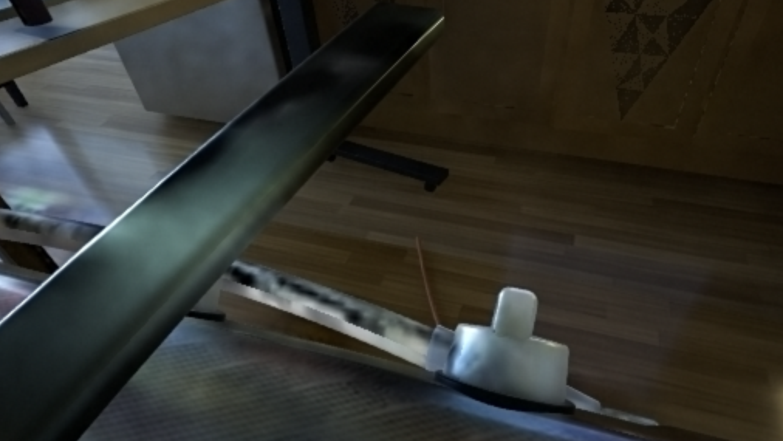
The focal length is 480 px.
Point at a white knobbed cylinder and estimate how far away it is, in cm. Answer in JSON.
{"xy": [523, 365], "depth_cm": 14.7}
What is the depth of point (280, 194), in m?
0.08
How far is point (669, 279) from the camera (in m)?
1.44
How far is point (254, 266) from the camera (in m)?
0.32
